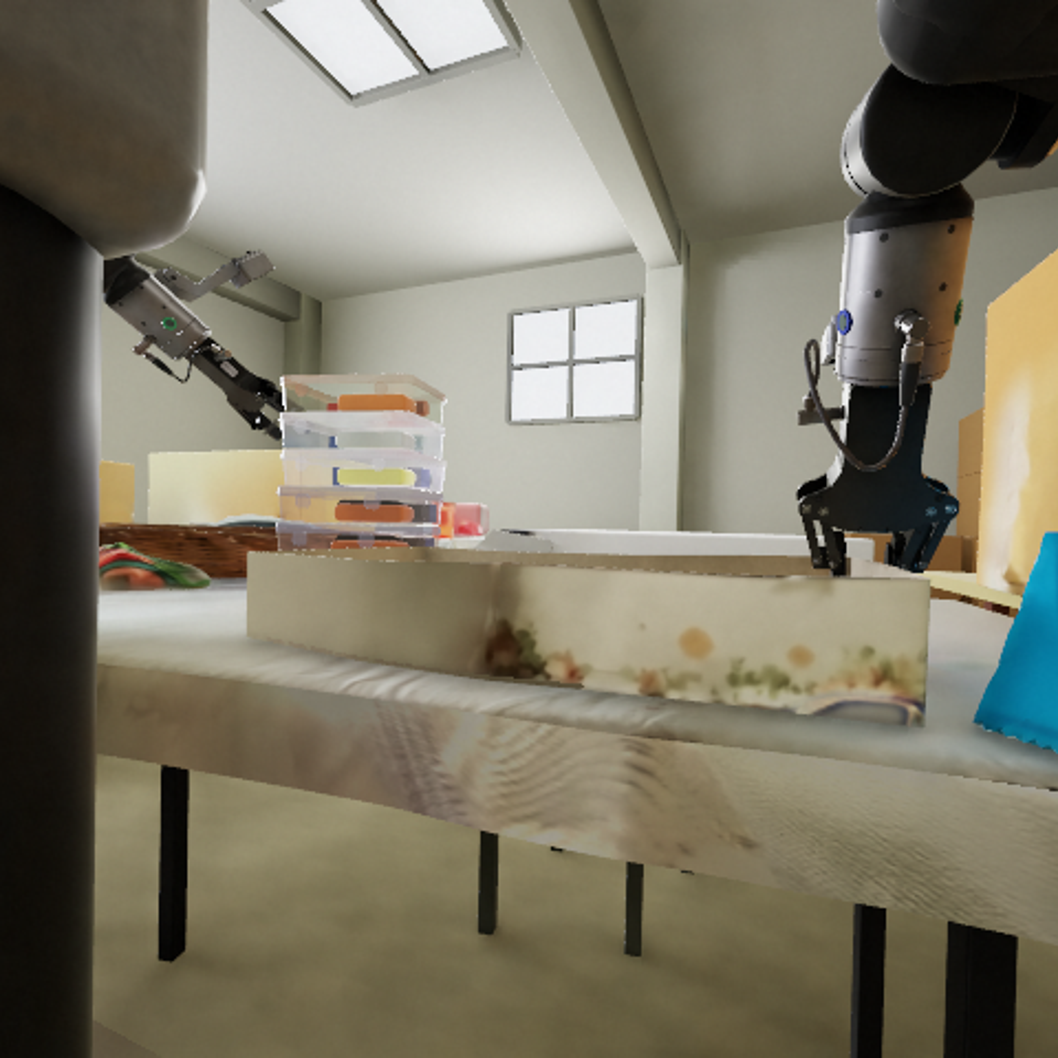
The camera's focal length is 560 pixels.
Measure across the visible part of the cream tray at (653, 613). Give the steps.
Physical size ≈ 41.8 cm
Opposite edges: (247, 572), (927, 647)
Size in the image = √((927 − 247)² + (647 − 572)²) = 684 px
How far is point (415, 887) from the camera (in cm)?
117.1
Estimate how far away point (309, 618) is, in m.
0.372
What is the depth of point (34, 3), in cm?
17.5
